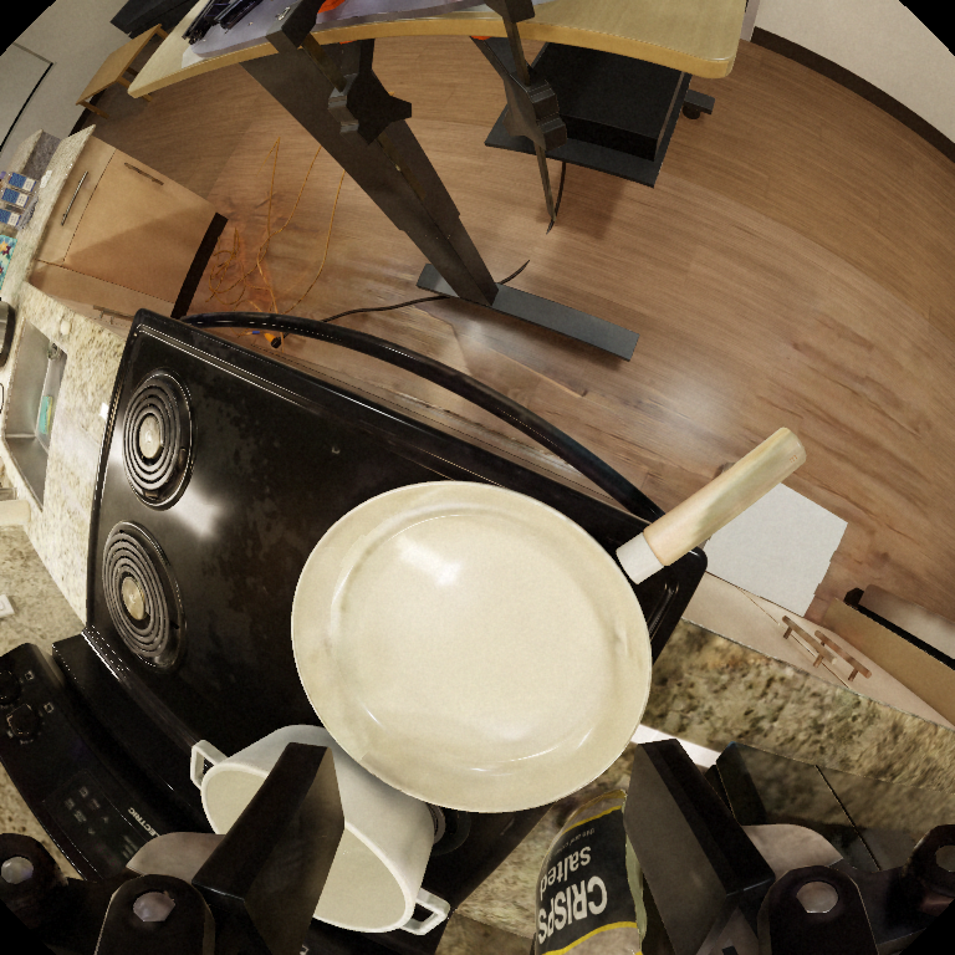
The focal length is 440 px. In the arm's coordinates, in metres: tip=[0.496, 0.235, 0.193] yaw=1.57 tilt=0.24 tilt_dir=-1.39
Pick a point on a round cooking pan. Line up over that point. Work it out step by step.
Round cooking pan: at (470, 639)
Where the gripper would land: (562, 540)
Offset right in the image ≈ -0.072 m
Offset up in the image ≈ -0.087 m
Image right, in the arm's axes = (cos(yaw), sin(yaw)) = (cos(1.57), sin(1.57)) = (0.001, 1.000)
Image up, in the arm's axes = (-sin(yaw), cos(yaw)) = (-1.000, 0.001)
Move = offset right * image right + offset up * image up = -0.072 * (0.001, 1.000) + (-0.087) * (-1.000, 0.001) = (0.087, -0.072) m
New position = tip + move = (0.496, 0.235) + (0.087, -0.072) = (0.583, 0.163) m
Distance to move = sqrt(0.087^2 + (-0.072)^2) = 0.113 m
Lined up to begin with (within 0.02 m)? 0.113 >= 0.02, so no
